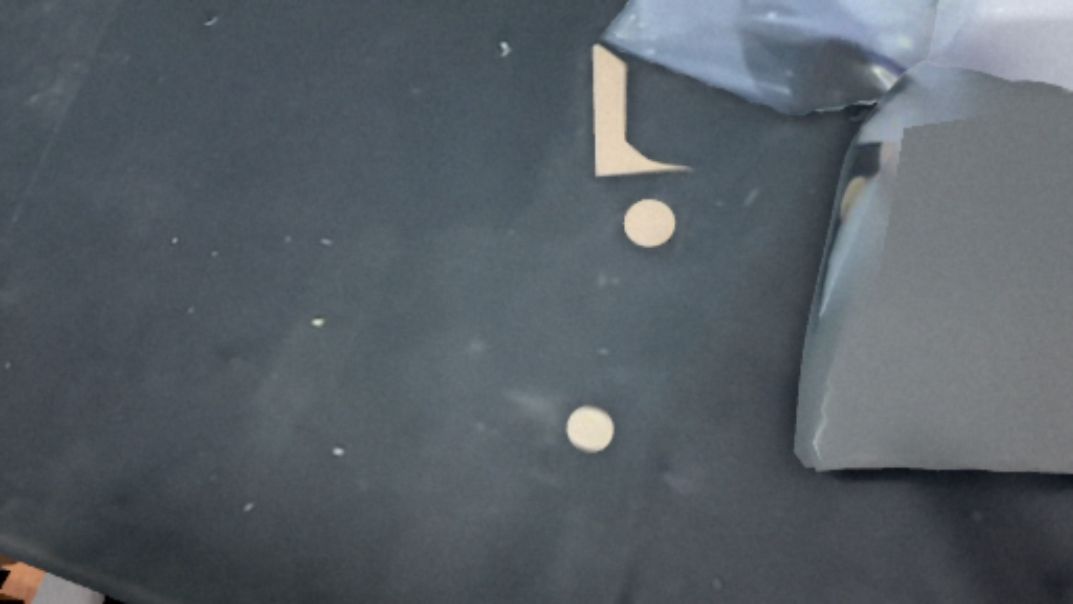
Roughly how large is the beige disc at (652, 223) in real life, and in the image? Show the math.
True span ≈ 1.7 cm
Edges: (624, 223), (674, 223)
Span in the image = 674 − 624 = 50 px
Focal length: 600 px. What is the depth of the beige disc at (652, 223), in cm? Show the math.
Distance from the camera = focal length × true span / span in the image = 600 × 1.7 / 50 = 20.4 cm
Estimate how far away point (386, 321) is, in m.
0.216
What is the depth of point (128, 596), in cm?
20.2
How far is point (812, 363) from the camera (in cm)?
18.2
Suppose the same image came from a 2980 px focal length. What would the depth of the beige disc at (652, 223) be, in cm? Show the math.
Distance from the camera = focal length × true span / span in the image = 2980 × 1.7 / 50 = 101.3 cm
